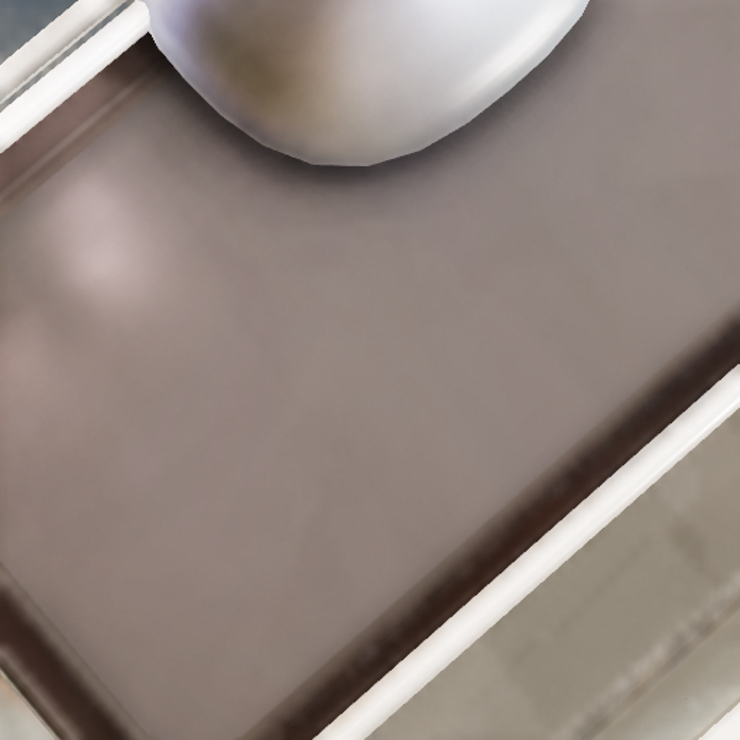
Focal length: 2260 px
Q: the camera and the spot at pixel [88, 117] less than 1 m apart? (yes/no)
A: Yes
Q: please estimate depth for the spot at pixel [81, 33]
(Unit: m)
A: 0.660 m
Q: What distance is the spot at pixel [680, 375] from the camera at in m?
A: 0.631 m
